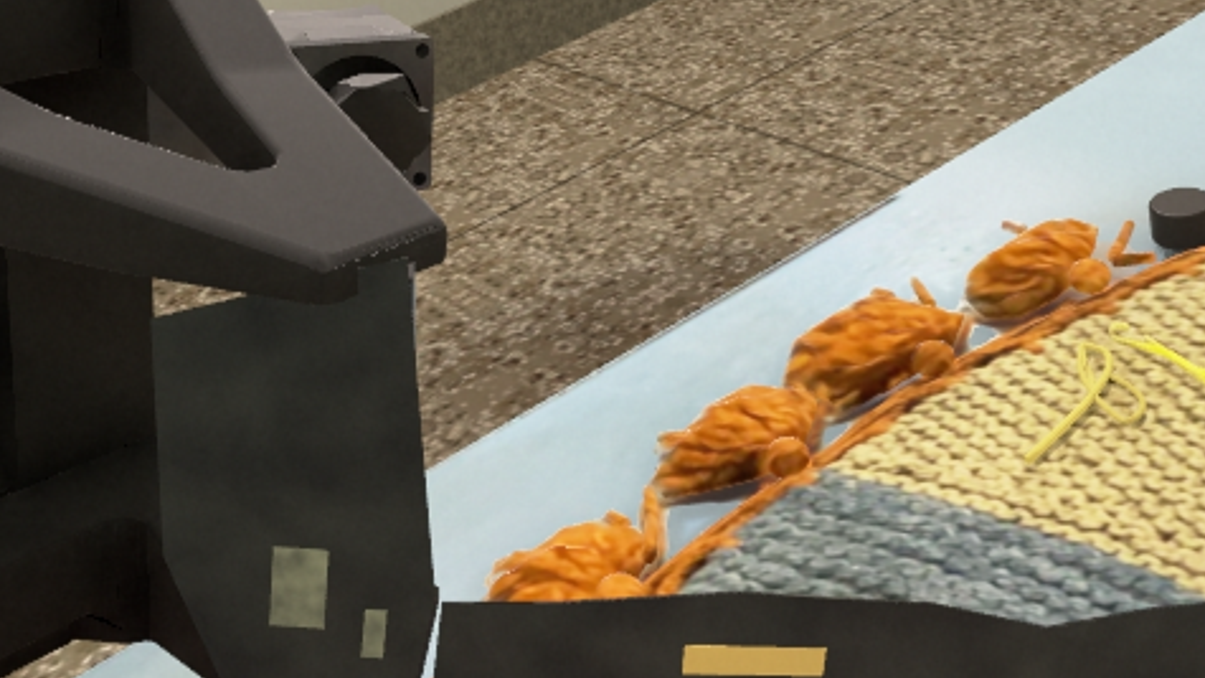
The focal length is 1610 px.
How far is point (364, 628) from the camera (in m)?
0.13
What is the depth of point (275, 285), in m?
0.12
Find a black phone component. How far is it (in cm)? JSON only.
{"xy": [323, 432], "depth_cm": 12.5}
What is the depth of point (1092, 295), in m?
0.38
